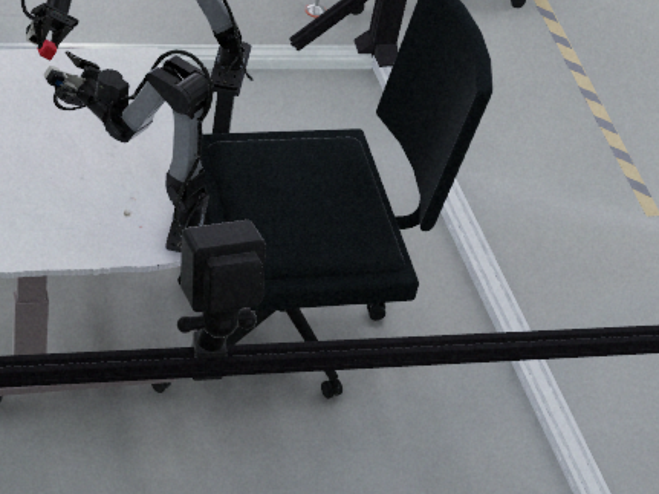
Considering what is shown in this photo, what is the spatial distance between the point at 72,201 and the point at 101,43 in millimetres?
1494

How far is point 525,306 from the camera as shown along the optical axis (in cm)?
445.3

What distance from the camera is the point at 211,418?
398.4 centimetres

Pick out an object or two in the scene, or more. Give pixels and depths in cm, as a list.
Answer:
- rolling seat [331, 240]: 384.0 cm

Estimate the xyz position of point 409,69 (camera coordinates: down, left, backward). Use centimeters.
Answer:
(-45.2, -20.3, -392.3)

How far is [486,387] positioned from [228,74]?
1101 mm

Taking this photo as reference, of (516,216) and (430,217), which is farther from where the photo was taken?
(516,216)

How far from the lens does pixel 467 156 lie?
4.89 m

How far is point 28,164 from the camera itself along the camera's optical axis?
3701 millimetres

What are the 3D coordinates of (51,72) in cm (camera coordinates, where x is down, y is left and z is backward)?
(-39.9, 63.6, -353.0)

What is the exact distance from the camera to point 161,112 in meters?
3.91

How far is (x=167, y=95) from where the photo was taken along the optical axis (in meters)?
3.36

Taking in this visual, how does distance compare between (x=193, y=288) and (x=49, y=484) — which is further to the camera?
(x=49, y=484)

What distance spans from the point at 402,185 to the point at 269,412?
102.4 centimetres

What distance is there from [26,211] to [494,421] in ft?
4.53

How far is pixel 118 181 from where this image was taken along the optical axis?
145.96 inches

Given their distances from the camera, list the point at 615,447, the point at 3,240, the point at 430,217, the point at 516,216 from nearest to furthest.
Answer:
1. the point at 3,240
2. the point at 430,217
3. the point at 615,447
4. the point at 516,216

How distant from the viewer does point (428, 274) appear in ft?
14.72
